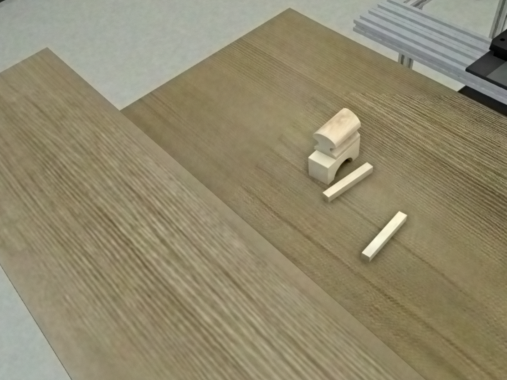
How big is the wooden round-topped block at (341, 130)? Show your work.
Actual size ≈ 5.6 cm
Edge pixels: (319, 151), (357, 117)
Size in the image = √((357 - 319)² + (151 - 117)²) = 51 px
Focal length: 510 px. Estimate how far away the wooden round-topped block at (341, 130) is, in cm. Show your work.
Distance = focal length · actual size / size in the image = 510 · 5.6 / 51 = 56.0 cm
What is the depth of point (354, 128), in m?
0.571
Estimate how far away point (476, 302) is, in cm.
48.7
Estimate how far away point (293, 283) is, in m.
0.376
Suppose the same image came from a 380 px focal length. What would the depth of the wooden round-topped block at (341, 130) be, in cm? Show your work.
Distance = focal length · actual size / size in the image = 380 · 5.6 / 51 = 41.7 cm
